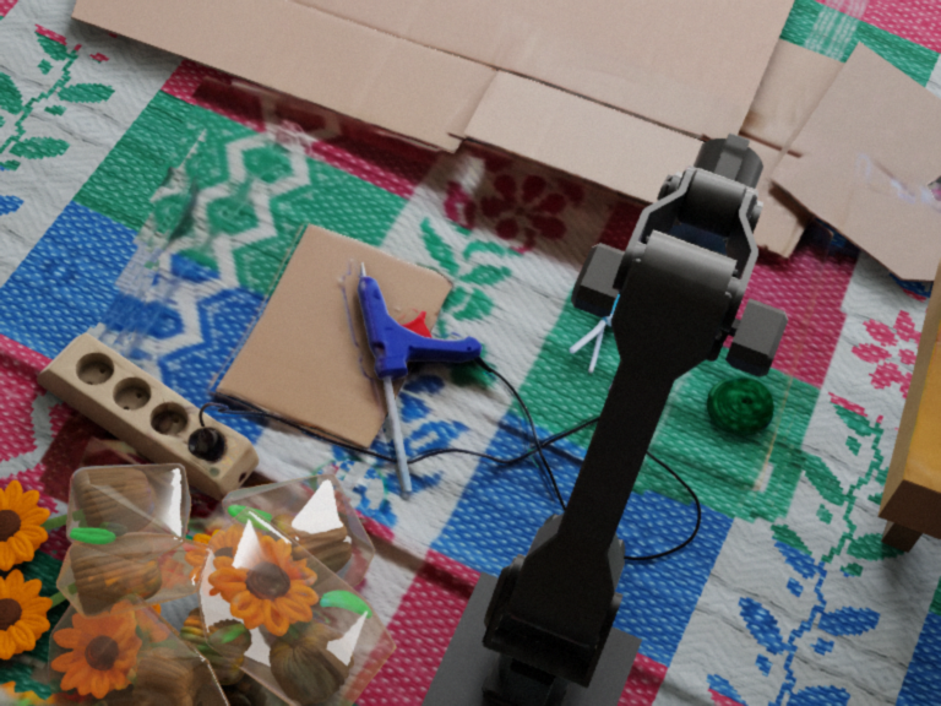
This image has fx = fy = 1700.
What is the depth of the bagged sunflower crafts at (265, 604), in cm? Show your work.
True span ≈ 18.4 cm
Opposite edges: (204, 556), (367, 684)
Span in pixels = √((367 − 204)² + (684 − 556)²) = 207 px
Distance from the camera = focal length × true span / span in pixels = 1700 × 18.4 / 207 = 151.1 cm
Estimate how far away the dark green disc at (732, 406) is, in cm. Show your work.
True span ≈ 6.7 cm
Opposite edges: (707, 406), (774, 406)
Span in pixels = 774 − 707 = 67 px
Distance from the camera = focal length × true span / span in pixels = 1700 × 6.7 / 67 = 170.0 cm
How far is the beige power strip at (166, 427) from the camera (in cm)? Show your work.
True span ≈ 21.7 cm
Opposite edges: (57, 356), (246, 480)
Span in pixels = √((246 − 57)² + (480 − 356)²) = 226 px
Distance from the camera = focal length × true span / span in pixels = 1700 × 21.7 / 226 = 163.2 cm
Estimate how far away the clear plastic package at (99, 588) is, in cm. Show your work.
True span ≈ 6.3 cm
Opposite edges: (84, 546), (108, 613)
Span in pixels = √((108 − 84)² + (613 − 546)²) = 71 px
Distance from the camera = focal length × true span / span in pixels = 1700 × 6.3 / 71 = 150.8 cm
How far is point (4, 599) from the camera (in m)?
1.508
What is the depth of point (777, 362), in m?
1.750
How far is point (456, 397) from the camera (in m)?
1.687
